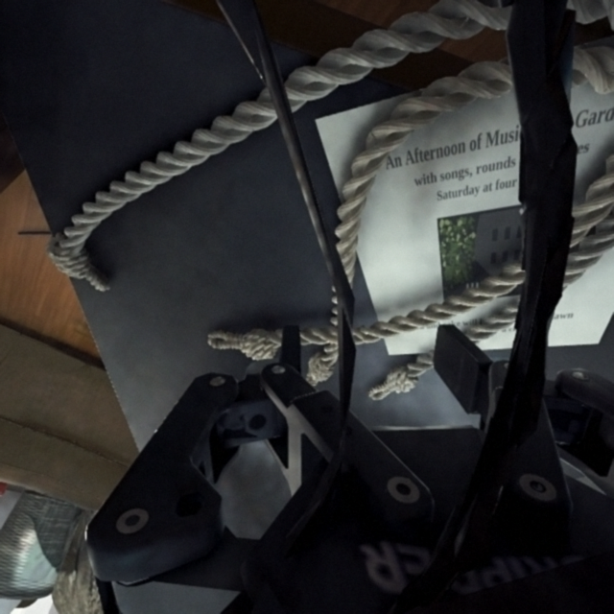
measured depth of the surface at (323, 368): 11 inches
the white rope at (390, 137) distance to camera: 5 inches
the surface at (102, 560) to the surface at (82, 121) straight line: 6 inches
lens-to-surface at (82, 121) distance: 6 inches
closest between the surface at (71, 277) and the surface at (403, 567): The surface at (403, 567)
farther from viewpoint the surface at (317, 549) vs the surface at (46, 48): The surface at (46, 48)
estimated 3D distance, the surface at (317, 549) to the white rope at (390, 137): 5 inches
